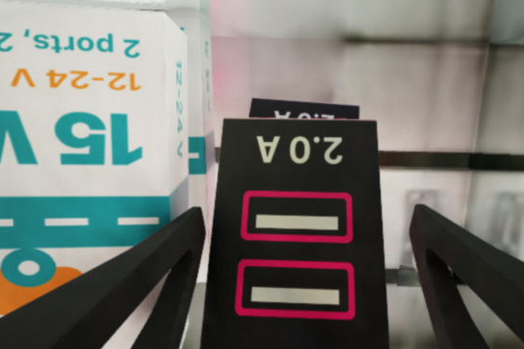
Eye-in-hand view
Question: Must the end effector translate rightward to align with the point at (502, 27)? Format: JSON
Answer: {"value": true}

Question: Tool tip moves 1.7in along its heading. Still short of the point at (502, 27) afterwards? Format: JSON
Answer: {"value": true}

